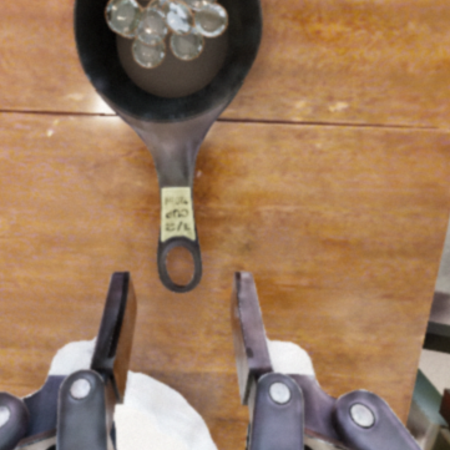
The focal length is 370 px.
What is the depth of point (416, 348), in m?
0.238
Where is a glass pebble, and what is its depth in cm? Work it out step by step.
Pixel: (152, 35)
Edges: (139, 22), (168, 31)
Apparent size = √((168 - 139)² + (31 - 22)²) = 30 px
True size ≈ 1.4 cm
Depth = focal length · true size / apparent size = 370 · 1.4 / 30 = 17.3 cm
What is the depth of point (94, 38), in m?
0.175
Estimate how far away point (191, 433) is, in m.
0.203
